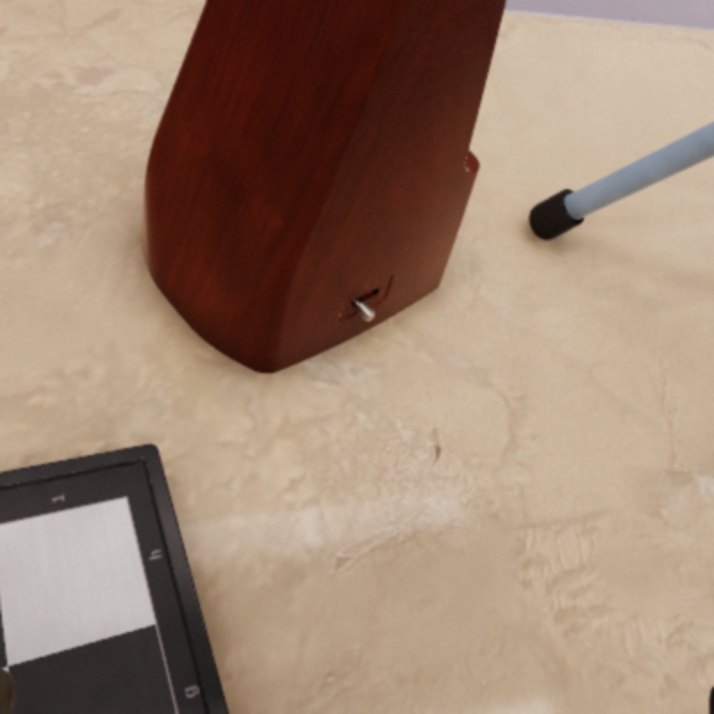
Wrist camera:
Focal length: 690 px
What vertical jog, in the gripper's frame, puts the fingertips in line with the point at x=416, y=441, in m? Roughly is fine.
Shift 0.01 meters down.
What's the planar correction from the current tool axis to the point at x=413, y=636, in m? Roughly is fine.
Move 0.04 meters right and 0.06 meters down.
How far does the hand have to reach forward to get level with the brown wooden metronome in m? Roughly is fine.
I'd say 0.13 meters.
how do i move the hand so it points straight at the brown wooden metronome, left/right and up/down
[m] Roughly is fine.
0.01 meters left and 0.07 meters up, roughly.
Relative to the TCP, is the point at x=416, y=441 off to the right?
Yes
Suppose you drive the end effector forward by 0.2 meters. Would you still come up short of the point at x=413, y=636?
No
